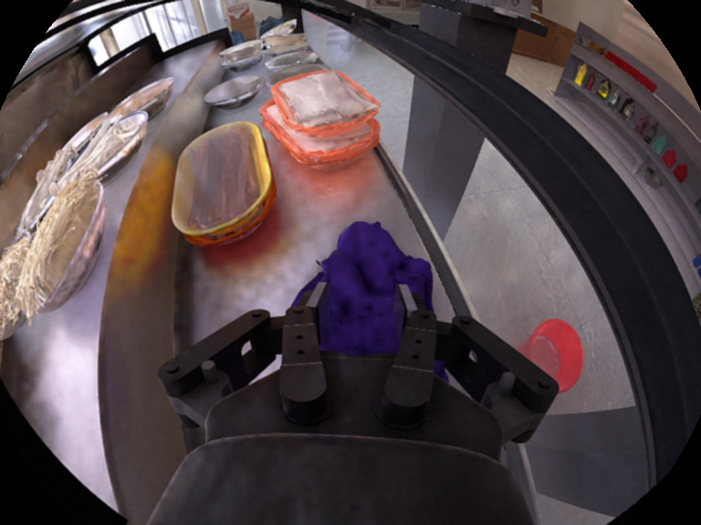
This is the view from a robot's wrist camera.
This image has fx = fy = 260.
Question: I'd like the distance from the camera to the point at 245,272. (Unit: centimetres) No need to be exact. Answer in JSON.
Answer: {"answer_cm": 26}

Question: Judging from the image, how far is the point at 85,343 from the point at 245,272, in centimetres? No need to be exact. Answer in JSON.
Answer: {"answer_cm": 17}

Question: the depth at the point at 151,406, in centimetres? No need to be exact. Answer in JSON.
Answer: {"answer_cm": 15}

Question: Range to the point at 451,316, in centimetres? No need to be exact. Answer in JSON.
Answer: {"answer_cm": 23}

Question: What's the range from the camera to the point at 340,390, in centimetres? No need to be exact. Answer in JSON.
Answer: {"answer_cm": 7}

